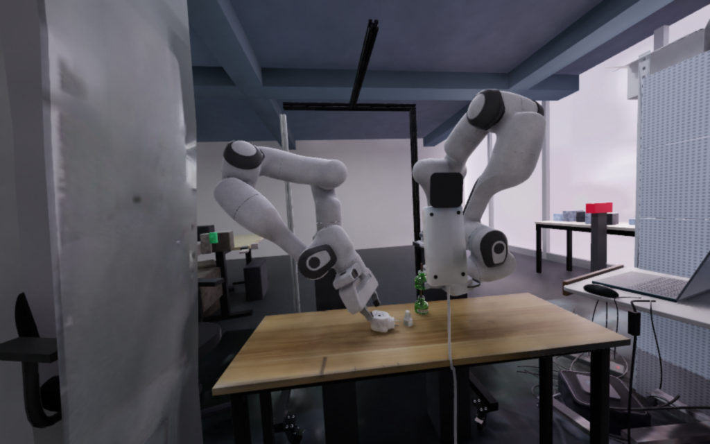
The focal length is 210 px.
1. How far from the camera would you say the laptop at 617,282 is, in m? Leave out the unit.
0.910
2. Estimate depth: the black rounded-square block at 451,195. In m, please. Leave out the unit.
0.464
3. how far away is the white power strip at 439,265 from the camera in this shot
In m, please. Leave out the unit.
0.478
